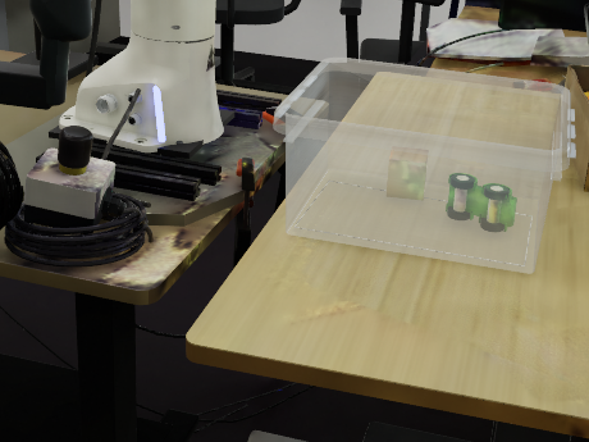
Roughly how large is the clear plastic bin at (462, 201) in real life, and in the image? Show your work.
True span ≈ 29.6 cm
Edges: (284, 139), (560, 181)
Span in pixels = √((560 - 284)² + (181 - 139)²) = 279 px
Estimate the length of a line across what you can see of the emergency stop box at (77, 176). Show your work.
True span ≈ 9.2 cm
Edges: (26, 176), (113, 176)
Span in pixels = 113 - 26 = 87 px
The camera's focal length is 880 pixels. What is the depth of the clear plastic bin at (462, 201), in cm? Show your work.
Distance = focal length × true span / span in pixels = 880 × 29.6 / 279 = 93.4 cm
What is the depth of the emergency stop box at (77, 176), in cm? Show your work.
Distance = focal length × true span / span in pixels = 880 × 9.2 / 87 = 93.1 cm
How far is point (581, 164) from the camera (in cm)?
120.0
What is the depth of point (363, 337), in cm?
83.2
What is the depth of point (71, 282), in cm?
92.7
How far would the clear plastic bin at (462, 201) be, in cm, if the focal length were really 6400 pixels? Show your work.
Distance = focal length × true span / span in pixels = 6400 × 29.6 / 279 = 679.0 cm
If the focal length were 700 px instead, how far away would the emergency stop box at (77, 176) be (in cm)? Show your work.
Distance = focal length × true span / span in pixels = 700 × 9.2 / 87 = 74.0 cm
